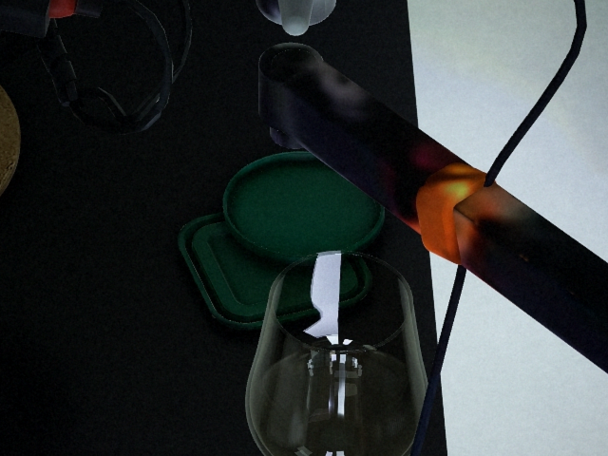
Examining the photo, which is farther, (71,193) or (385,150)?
(71,193)

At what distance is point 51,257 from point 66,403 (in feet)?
0.35

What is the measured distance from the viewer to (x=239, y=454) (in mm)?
1376

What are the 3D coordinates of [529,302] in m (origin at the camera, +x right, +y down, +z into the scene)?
(0.071, 0.024, 0.868)

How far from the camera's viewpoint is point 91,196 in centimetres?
151.4

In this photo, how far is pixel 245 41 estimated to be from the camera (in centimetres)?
161.6

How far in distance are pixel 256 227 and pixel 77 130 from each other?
136mm

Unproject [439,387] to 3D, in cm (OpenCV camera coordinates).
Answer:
(7.0, 8.2, 141.3)

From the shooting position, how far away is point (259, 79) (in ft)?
3.04

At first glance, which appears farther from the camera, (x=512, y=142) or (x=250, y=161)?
(x=250, y=161)

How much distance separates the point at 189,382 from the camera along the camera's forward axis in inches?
55.59

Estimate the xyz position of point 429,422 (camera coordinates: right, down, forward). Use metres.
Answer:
(0.064, 0.099, 1.395)

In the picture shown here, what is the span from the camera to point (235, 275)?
146.3 centimetres

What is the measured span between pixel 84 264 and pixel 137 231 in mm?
38

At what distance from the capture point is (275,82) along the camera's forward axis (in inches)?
36.19

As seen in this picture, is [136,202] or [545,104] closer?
[545,104]

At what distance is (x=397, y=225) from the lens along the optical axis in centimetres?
150.2

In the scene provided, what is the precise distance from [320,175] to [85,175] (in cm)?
13.1

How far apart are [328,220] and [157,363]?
13.5 centimetres

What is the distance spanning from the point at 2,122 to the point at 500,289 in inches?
27.93

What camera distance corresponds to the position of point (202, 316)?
1.45 meters

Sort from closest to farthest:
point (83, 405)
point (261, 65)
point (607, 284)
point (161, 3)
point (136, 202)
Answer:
point (607, 284)
point (261, 65)
point (83, 405)
point (136, 202)
point (161, 3)

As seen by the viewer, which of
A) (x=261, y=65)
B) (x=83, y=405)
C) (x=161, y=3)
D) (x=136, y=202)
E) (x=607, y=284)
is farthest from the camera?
(x=161, y=3)
